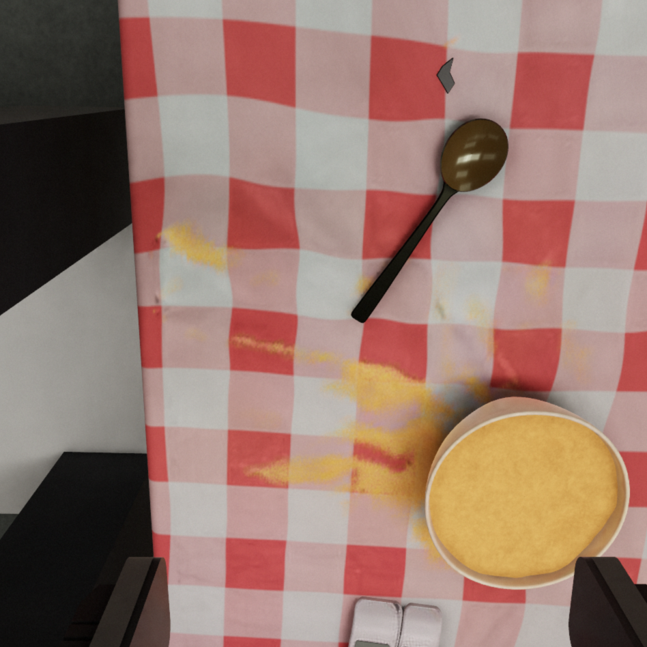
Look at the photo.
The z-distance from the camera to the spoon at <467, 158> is 421 millimeters.
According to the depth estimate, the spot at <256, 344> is 460 millimeters from the camera.
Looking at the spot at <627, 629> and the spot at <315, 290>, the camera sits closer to the spot at <627, 629>.
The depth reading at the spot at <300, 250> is 441 millimeters.
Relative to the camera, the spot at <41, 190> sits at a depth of 645 millimeters.
